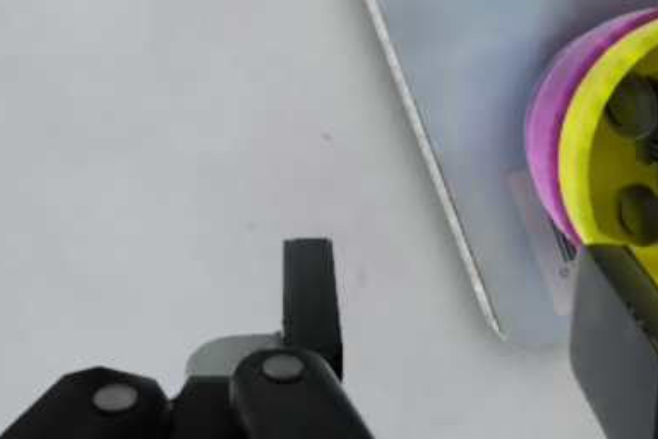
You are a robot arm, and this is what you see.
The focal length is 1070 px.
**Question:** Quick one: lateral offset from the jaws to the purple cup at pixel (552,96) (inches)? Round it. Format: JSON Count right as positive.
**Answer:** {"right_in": 1}

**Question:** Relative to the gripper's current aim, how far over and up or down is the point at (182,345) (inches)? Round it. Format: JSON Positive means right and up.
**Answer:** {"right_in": -2, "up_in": -2}

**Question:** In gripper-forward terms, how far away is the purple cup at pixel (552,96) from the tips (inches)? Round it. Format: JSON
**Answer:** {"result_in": 2}

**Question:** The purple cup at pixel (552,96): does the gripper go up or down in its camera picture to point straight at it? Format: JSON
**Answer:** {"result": "up"}

